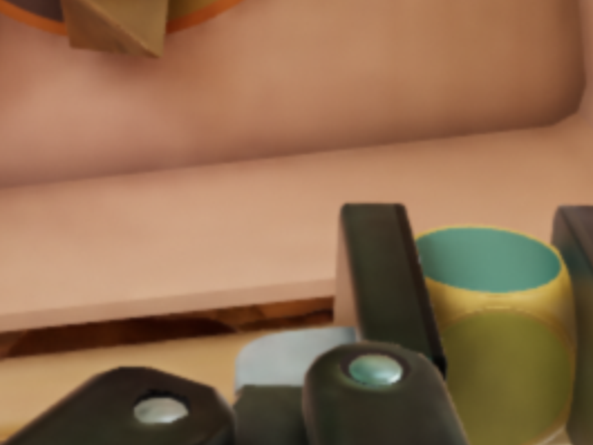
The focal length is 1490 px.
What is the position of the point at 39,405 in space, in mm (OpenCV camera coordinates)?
(-38, 27, 220)

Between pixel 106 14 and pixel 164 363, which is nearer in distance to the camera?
pixel 164 363

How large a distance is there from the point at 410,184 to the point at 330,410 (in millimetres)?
175

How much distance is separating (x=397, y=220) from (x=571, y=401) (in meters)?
0.027

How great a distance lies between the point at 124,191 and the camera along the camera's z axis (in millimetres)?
308

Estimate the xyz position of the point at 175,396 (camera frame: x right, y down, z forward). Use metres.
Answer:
(-0.010, 0.014, 0.122)

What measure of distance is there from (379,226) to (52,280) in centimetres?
11.8

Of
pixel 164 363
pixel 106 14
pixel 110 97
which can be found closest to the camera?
pixel 164 363

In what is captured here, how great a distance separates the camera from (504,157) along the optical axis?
0.300 metres

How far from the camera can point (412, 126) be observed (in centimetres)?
31.7

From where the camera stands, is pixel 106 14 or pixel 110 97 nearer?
pixel 106 14

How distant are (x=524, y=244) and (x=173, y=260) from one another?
110 mm

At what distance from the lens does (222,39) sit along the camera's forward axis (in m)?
0.313

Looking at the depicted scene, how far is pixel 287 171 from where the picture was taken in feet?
1.012

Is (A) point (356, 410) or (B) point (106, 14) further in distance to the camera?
(B) point (106, 14)

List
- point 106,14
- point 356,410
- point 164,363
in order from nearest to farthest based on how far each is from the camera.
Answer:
1. point 356,410
2. point 164,363
3. point 106,14

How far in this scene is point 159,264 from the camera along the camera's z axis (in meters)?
0.266

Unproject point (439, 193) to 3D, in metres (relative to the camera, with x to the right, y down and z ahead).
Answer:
(0.027, -0.006, 0.285)

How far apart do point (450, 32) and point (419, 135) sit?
0.023 metres

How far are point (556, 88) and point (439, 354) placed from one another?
0.621 feet

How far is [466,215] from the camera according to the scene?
0.272 m

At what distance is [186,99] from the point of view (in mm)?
316

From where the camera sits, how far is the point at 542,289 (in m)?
0.159
